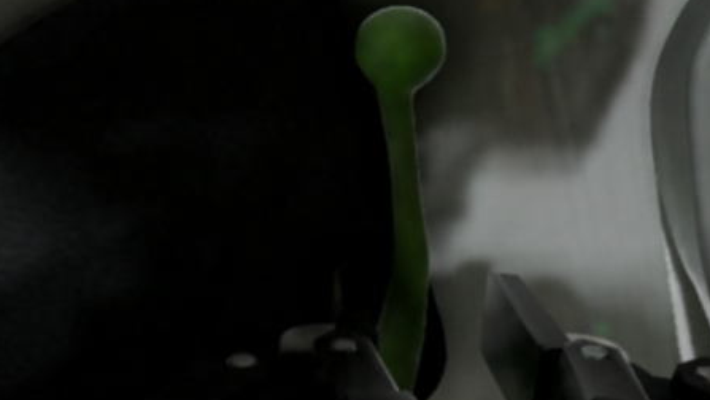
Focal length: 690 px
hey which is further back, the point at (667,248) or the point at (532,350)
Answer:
the point at (667,248)
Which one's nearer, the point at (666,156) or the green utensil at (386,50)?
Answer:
the green utensil at (386,50)
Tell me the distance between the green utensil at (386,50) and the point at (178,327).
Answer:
around 0.092 meters
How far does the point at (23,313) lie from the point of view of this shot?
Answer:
around 0.167 meters
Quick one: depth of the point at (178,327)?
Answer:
around 0.178 meters
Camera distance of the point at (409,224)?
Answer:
around 0.160 meters
